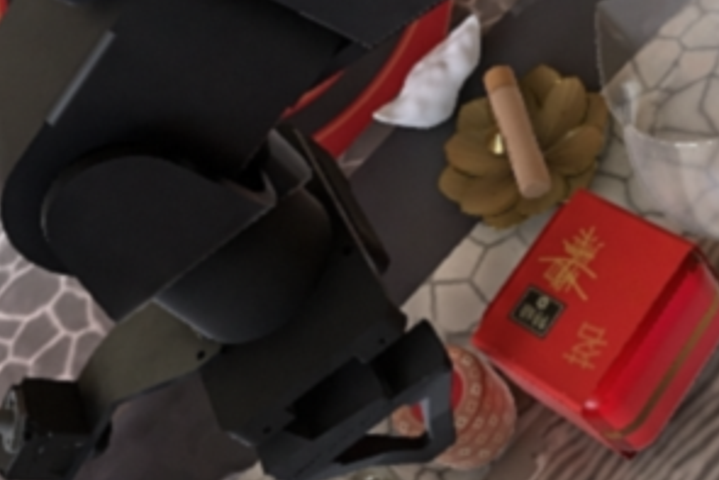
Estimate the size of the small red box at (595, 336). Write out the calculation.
Actual size ≈ 8.3 cm
Edge pixels: (549, 406), (667, 229)
Size in the image = √((667 − 549)² + (406 − 229)²) = 213 px
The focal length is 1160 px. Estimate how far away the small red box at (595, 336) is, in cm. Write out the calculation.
Depth = focal length × actual size / size in the image = 1160 × 8.3 / 213 = 45.2 cm
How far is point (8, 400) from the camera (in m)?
0.376
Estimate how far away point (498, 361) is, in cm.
45.5
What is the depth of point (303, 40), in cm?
30.6
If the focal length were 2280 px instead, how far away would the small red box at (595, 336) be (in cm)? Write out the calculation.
Depth = focal length × actual size / size in the image = 2280 × 8.3 / 213 = 88.8 cm
